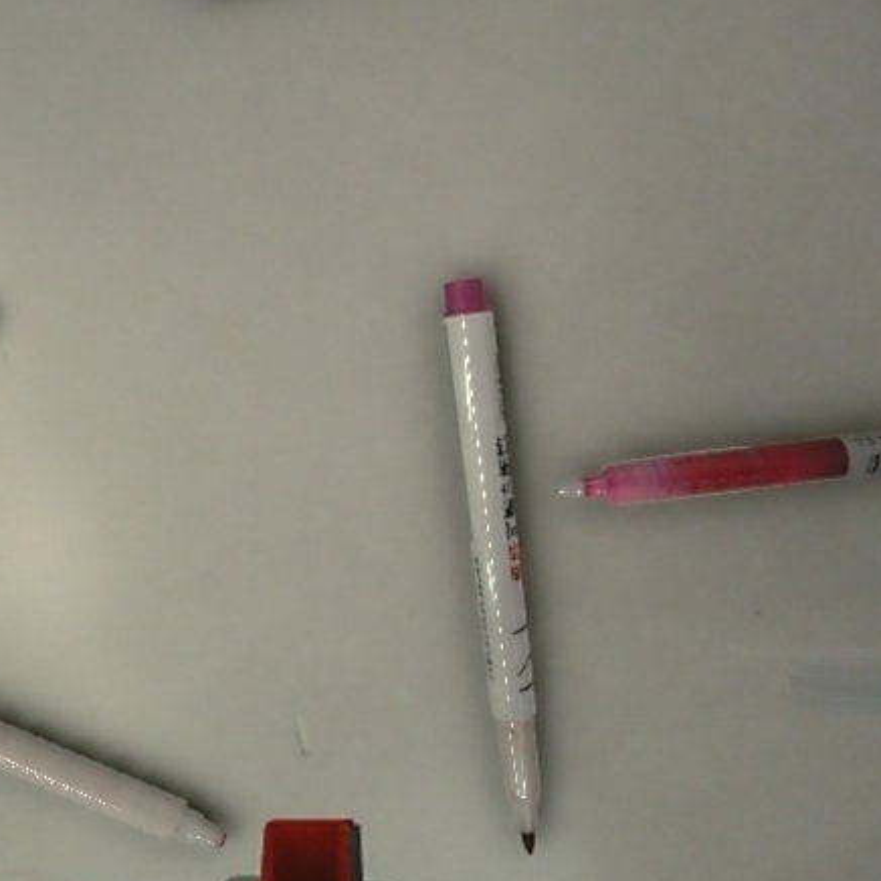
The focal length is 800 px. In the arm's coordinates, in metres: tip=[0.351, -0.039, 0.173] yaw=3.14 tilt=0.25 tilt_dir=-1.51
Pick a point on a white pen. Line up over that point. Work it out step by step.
White pen: pixel (504, 574)
Going straight down, the gripper lands at: (323, 634)
Error right in the picture ~ 0.041 m
Error up in the picture ~ 0.019 m
Picture right, in the arm's axes = (cos(yaw), sin(yaw)) = (cos(3.14), sin(3.14)) = (-1.000, 0.002)
Picture up, in the arm's axes = (-sin(yaw), cos(yaw)) = (-0.002, -1.000)
Move = error right * picture right + error up * picture up = 0.041 * (-1.000, 0.002) + 0.019 * (-0.002, -1.000) = (-0.041, -0.019) m
New position = tip + move = (0.351, -0.039) + (-0.041, -0.019) = (0.310, -0.058) m
Length of the move = sqrt((-0.041)**2 + (-0.019)**2) = 0.045 m
Lined up before moving (within 0.02 m)? 0.045 >= 0.02, so no
